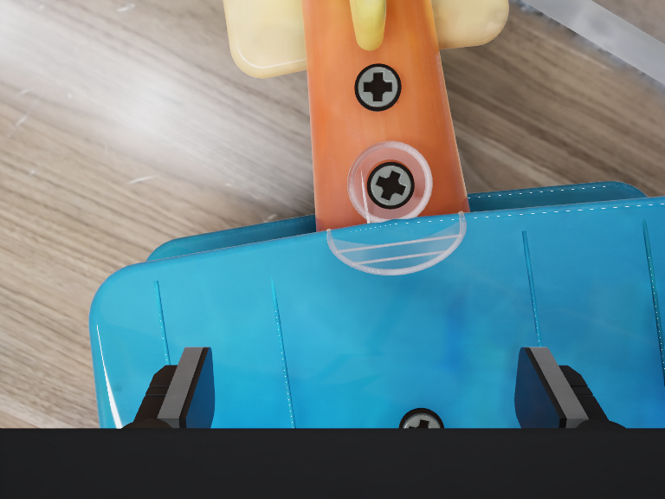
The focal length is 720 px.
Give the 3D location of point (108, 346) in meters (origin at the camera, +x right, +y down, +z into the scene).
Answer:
(-0.085, 0.037, 0.274)

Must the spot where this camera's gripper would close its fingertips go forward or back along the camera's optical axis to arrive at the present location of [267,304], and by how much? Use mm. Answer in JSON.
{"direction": "forward", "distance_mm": 62}

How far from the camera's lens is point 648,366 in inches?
10.42

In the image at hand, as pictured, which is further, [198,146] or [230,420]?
[198,146]

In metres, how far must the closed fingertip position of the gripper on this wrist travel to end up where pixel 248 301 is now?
0.08

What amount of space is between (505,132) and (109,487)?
1.202ft

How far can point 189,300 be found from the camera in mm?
273

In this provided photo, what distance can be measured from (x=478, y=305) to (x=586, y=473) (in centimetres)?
22.6

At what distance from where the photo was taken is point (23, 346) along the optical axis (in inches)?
17.00

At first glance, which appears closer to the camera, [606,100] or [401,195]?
[401,195]

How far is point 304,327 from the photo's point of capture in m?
0.27

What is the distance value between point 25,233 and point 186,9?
0.15 meters

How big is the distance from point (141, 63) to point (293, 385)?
0.20 metres

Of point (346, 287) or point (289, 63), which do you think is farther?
point (289, 63)

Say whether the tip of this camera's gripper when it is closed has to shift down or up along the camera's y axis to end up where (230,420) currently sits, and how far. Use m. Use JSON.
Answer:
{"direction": "down", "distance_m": 0.031}

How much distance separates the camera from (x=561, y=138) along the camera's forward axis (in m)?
0.39

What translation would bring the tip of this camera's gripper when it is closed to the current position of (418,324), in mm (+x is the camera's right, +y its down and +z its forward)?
(23, -6, 59)

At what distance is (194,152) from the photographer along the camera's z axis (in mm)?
391

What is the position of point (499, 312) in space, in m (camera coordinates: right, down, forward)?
(0.061, 0.023, 0.266)

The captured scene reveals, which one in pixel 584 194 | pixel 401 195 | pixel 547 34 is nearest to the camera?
pixel 401 195

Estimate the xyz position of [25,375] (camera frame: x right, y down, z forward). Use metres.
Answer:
(-0.186, 0.076, 0.438)

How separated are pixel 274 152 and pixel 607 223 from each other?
0.615 feet

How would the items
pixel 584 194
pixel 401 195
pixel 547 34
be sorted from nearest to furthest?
pixel 401 195, pixel 584 194, pixel 547 34

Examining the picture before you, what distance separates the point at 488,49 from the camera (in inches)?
14.61

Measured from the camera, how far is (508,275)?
0.27 m

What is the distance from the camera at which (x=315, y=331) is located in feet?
0.89

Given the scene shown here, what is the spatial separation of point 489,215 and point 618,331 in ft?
0.21
